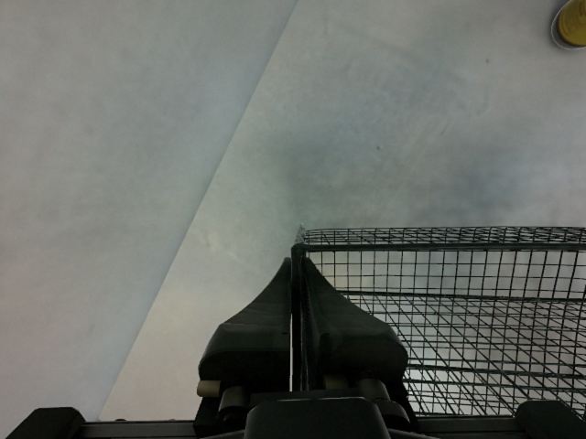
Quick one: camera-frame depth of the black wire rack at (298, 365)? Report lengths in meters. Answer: It's roughly 0.074 meters from the lens.
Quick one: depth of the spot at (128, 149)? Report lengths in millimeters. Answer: Maybe 143 millimeters.
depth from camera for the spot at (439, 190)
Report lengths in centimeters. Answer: About 22.6 centimeters from the camera.
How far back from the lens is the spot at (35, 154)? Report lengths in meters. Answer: Approximately 0.101 meters.
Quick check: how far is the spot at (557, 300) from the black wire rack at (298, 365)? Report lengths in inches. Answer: It's about 9.8 inches.
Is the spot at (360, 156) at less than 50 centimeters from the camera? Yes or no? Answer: Yes.
